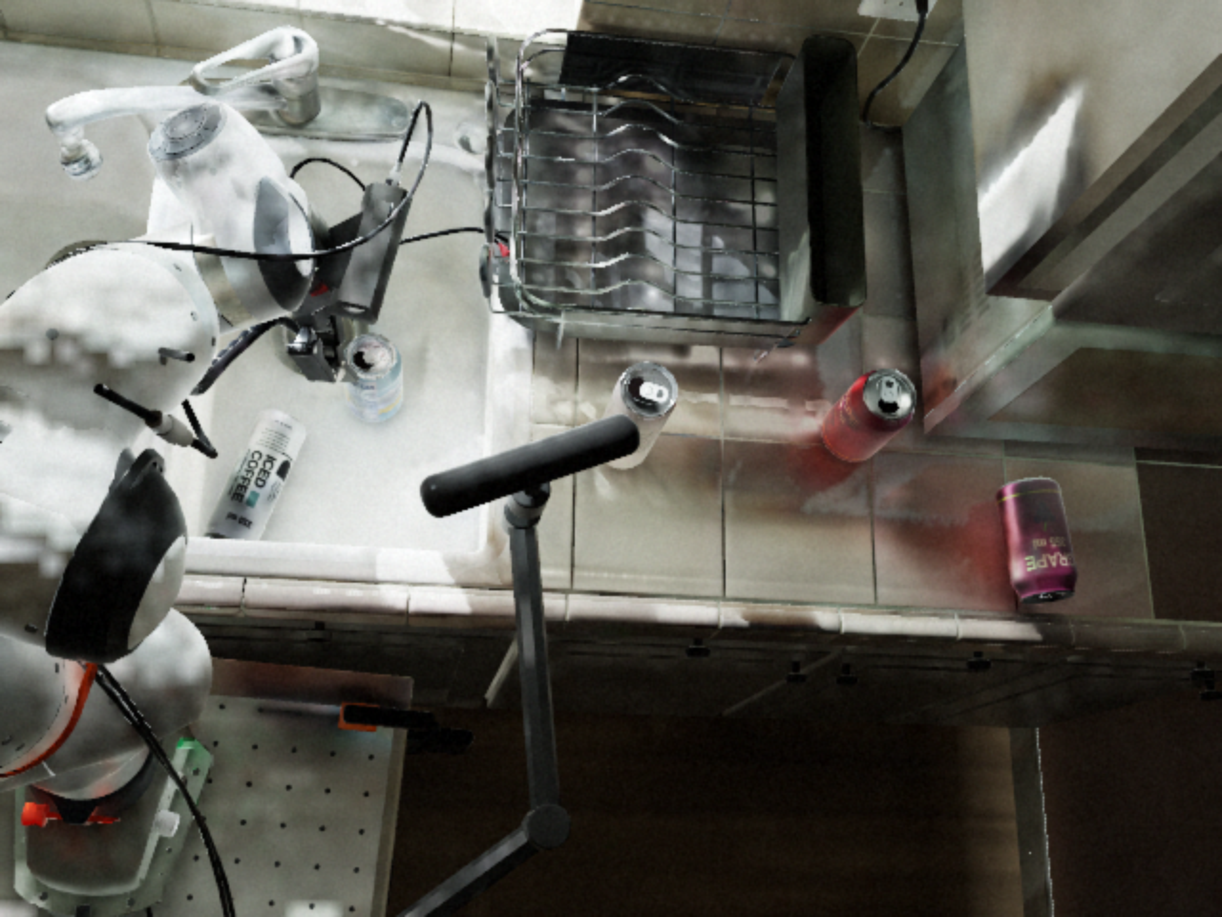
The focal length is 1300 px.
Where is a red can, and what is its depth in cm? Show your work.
Location: (856, 413)
Edge pixels: (845, 391), (891, 437)
Size in pixels = √((891 - 845)² + (437 - 391)²) = 65 px
Real size ≈ 6.4 cm
Depth = focal length × real size / size in pixels = 1300 × 6.4 / 65 = 128.0 cm
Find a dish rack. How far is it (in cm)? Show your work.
Location: (589, 54)
Edge pixels: (643, 341), (653, 38)
Size in pixels = √((653 - 643)² + (341 - 38)²) = 303 px
Real size ≈ 32.9 cm
Depth = focal length × real size / size in pixels = 1300 × 32.9 / 303 = 141.2 cm
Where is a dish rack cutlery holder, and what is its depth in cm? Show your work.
Location: (837, 251)
Edge pixels: (817, 34), (824, 341)
Size in pixels = √((824 - 817)² + (341 - 34)²) = 307 px
Real size ≈ 32.7 cm
Depth = focal length × real size / size in pixels = 1300 × 32.7 / 307 = 138.5 cm
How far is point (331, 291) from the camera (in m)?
1.16
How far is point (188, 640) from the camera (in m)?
0.99
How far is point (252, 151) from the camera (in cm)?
104.9
